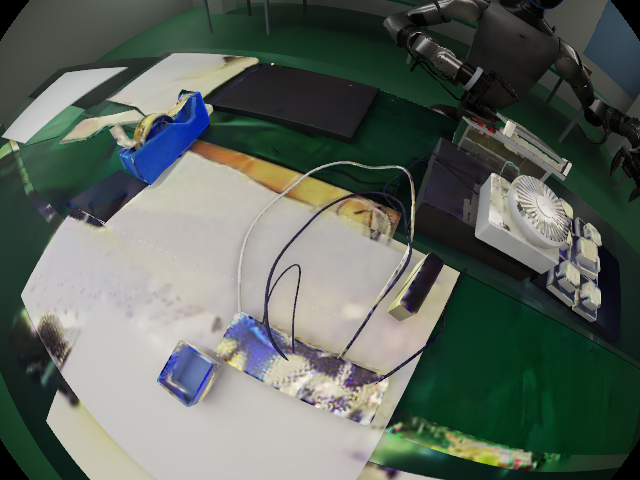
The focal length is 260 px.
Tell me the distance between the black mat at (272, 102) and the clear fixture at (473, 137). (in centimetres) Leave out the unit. 47.0
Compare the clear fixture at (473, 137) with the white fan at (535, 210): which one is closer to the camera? white fan
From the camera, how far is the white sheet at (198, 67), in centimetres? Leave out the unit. 69.9
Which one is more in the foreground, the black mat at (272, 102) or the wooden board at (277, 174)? wooden board
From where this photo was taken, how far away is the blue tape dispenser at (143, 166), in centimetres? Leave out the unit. 42.4
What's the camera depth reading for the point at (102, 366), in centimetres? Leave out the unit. 29.0
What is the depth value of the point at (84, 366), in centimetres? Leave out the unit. 28.2
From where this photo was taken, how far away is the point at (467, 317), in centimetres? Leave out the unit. 37.3
